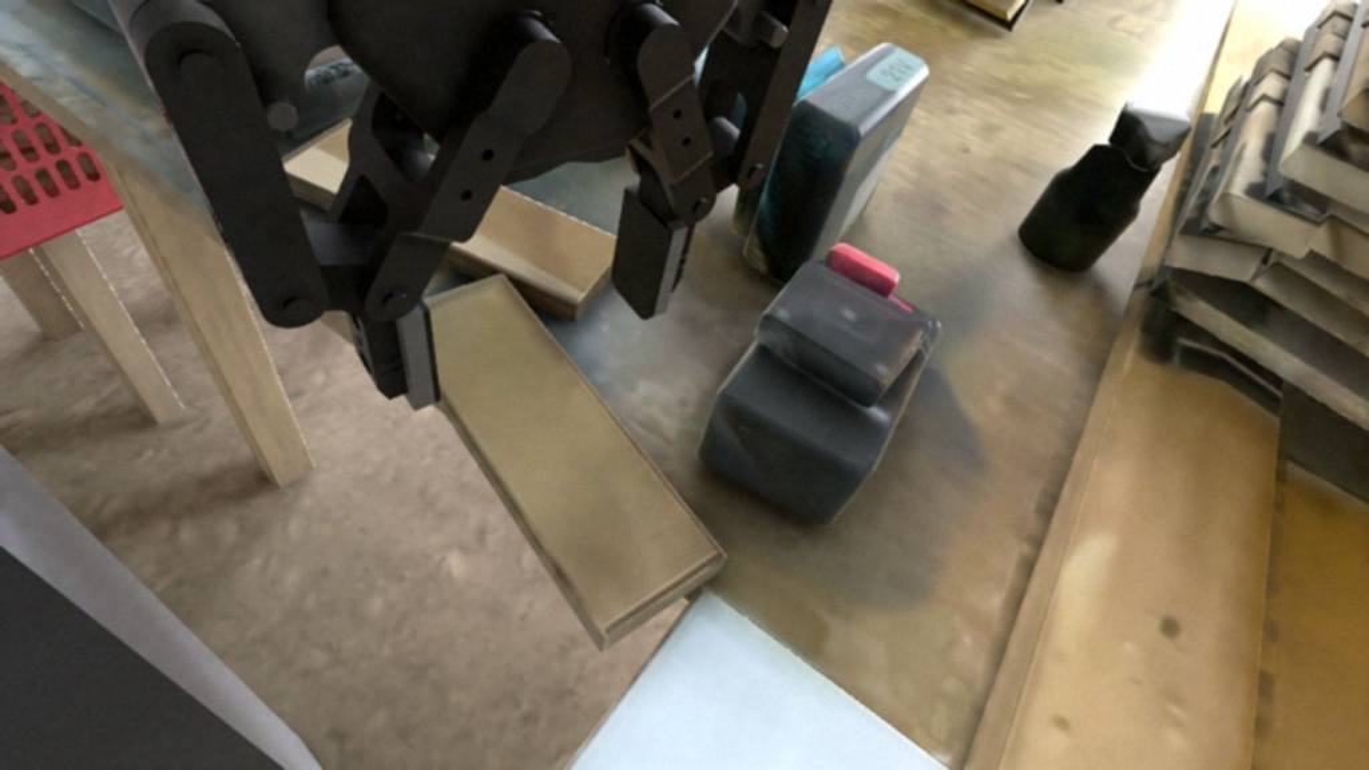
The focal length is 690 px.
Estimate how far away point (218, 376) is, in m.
0.819
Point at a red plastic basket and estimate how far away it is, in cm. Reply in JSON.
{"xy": [18, 230], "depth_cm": 69.2}
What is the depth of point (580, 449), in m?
0.235
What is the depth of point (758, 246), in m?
0.317
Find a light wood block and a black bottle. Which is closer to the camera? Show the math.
Light wood block: pixel (608, 576), depth: about 20.9 cm
Black bottle: pixel (1062, 211), depth: about 35.7 cm
Compare the depths: 20.9 < 35.7
Closer: light wood block
